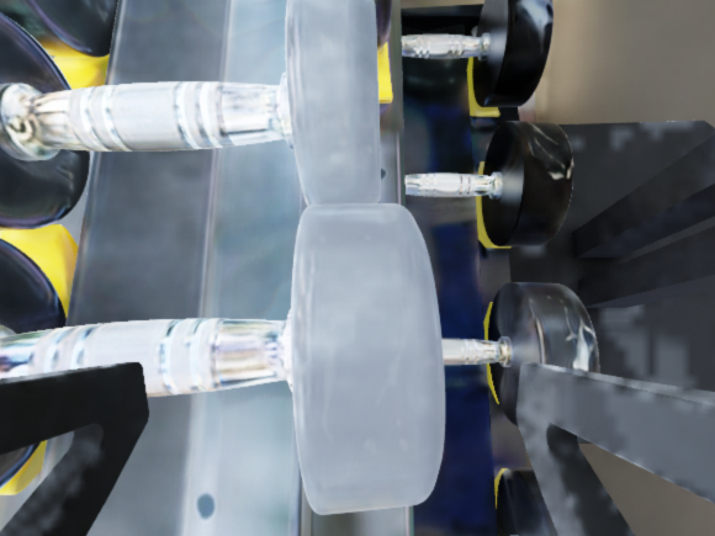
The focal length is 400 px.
**What's the distance to pixel (541, 410) from the camera position? Roughly is fine. Tell me briefly.**
About 8 cm from the camera.

**Which of these is closer to the viewer: pixel (554, 180) or pixel (661, 382)? Tell me briefly.**
I'd say pixel (554, 180).

**So how far away from us is pixel (81, 361) in this picture? Roughly is fine. Tell me briefly.**
Looks like 16 cm.

**Pixel (661, 286) to pixel (56, 304), how far? Roughly is fine. Tell me briefly.**
My estimate is 62 cm.

**Checking: how far is pixel (477, 482) from my camera right now? Roughly is fine. Tell me briefly.**
Roughly 54 cm from the viewpoint.

